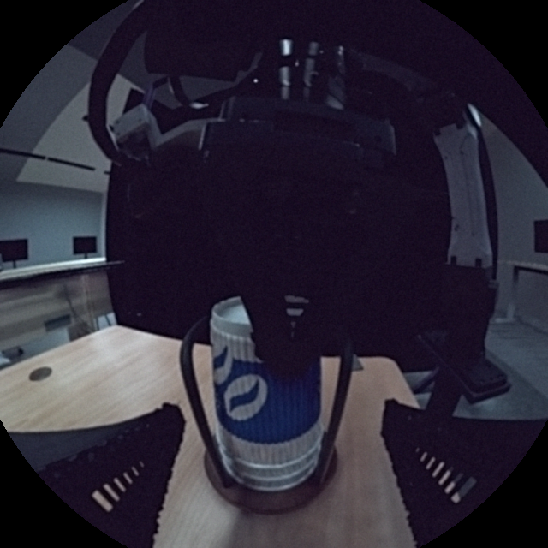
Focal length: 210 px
| the brown round cup holder at (232, 492) z distance from camera (m) | 0.088 |
| depth to the spot at (312, 413) (m) | 0.098 |
| farther object (the spot at (121, 217) | the spot at (483, 380)) | spot at (121, 217) |
| foreground pick, the spot at (308, 509) vs the spot at (104, 277) | spot at (308, 509) |
| Distance (the brown round cup holder at (232, 492), the spot at (308, 509)) (m) | 0.054 |
